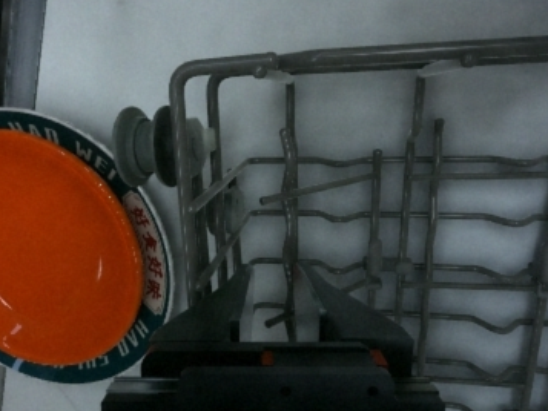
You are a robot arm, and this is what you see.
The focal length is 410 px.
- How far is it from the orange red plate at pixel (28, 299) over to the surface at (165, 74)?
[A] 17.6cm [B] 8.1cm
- [A] 17.6cm
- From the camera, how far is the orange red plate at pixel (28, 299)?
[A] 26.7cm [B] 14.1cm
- [A] 26.7cm
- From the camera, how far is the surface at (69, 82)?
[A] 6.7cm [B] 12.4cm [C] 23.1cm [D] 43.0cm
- [C] 23.1cm
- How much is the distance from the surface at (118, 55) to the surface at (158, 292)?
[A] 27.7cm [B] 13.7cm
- [B] 13.7cm
